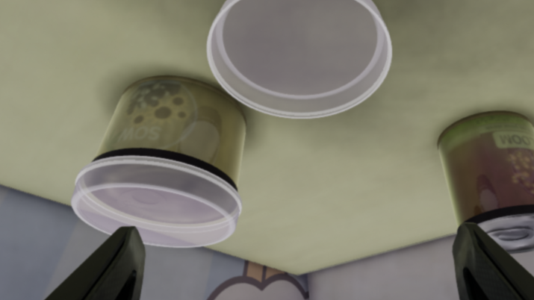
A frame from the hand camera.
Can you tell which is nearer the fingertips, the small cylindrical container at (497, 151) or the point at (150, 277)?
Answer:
the small cylindrical container at (497, 151)
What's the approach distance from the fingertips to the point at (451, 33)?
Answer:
approx. 9.2 centimeters
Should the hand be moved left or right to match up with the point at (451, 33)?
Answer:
right
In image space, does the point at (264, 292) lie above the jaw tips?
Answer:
no
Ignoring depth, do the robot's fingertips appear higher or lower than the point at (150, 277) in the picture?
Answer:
higher
